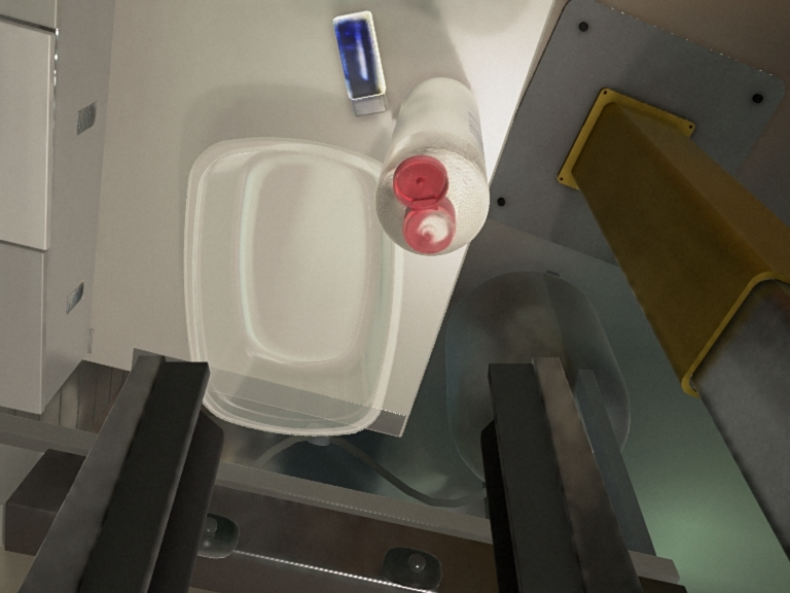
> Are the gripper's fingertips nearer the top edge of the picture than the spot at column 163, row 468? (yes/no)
Yes
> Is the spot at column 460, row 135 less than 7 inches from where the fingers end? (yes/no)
No
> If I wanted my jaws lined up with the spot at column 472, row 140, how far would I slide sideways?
Right: 2 inches
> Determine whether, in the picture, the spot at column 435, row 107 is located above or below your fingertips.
Above
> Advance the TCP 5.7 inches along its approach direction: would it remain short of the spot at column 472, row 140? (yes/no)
Yes
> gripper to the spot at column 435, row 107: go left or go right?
Right
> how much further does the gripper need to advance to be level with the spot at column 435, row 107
13 inches
